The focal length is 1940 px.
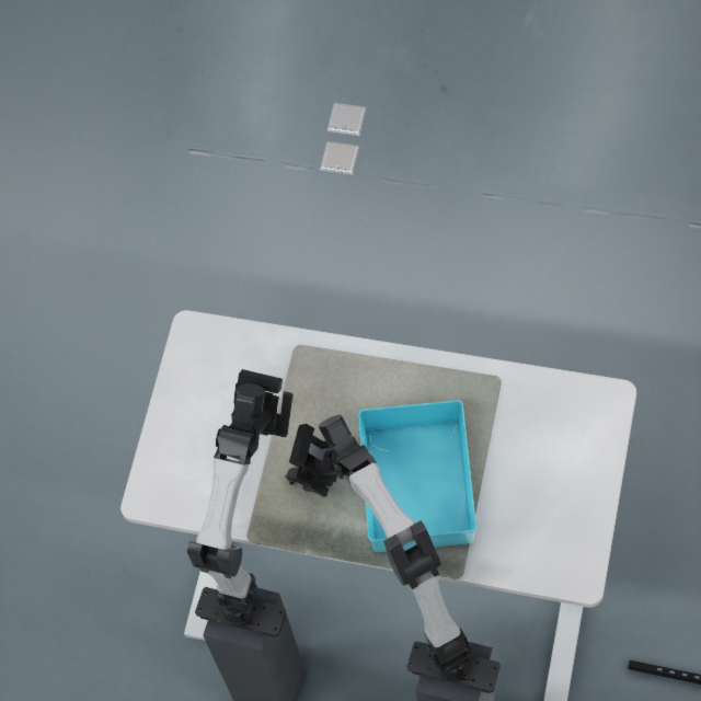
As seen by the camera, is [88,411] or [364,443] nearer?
[364,443]

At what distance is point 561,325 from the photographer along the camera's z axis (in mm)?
5345

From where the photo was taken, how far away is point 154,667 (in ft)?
16.420

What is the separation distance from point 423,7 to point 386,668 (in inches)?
80.75

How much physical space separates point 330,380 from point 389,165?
125.2 cm

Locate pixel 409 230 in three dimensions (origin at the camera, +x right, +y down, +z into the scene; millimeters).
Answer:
(166, -340, 5513)

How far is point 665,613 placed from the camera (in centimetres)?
496.4

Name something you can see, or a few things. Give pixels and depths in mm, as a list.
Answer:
- floor socket (338, 118): 5689 mm
- power strip (639, 666): 4883 mm

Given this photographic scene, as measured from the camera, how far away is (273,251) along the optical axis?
18.100 ft

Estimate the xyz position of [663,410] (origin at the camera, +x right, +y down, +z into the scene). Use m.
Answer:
(0.838, 0.160, 5.212)

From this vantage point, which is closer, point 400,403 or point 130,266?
point 400,403

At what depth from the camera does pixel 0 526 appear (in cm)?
521.0

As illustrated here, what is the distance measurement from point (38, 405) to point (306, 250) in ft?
2.843

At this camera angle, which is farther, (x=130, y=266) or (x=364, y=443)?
(x=130, y=266)

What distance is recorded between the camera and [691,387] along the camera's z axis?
523.5 centimetres

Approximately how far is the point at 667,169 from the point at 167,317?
148.1 cm

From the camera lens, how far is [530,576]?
4283 mm

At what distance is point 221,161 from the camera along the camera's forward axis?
5661mm
